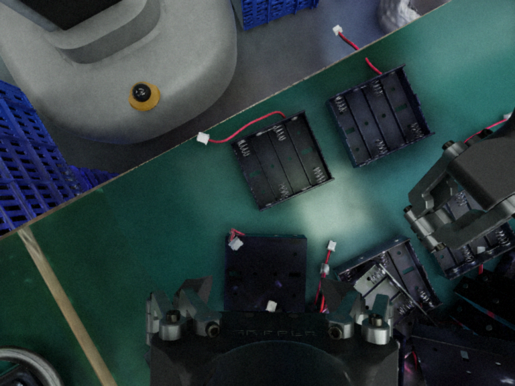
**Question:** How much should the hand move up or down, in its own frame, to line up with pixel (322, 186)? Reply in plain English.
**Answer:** Around 70 millimeters up, I think.

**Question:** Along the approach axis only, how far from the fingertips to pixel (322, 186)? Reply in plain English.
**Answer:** 16 millimeters along the approach axis.

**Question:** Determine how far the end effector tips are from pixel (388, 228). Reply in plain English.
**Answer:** 109 millimeters, roughly.

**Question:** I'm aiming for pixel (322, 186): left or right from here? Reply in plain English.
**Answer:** I'm going with right.

